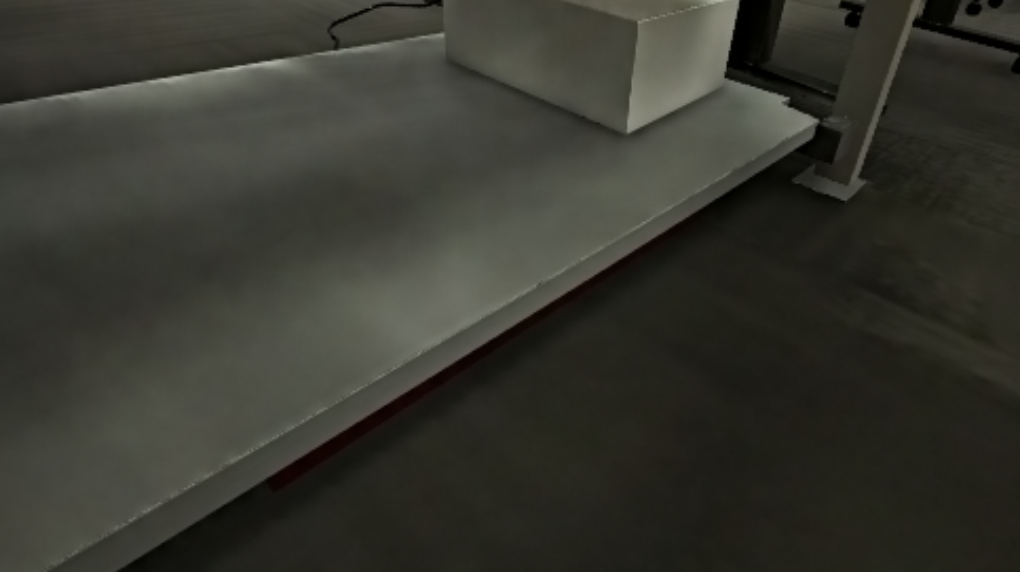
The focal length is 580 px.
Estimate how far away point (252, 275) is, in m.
0.458
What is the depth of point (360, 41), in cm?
144.9
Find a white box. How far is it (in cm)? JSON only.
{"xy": [668, 60], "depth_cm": 77.1}
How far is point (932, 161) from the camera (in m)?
1.079
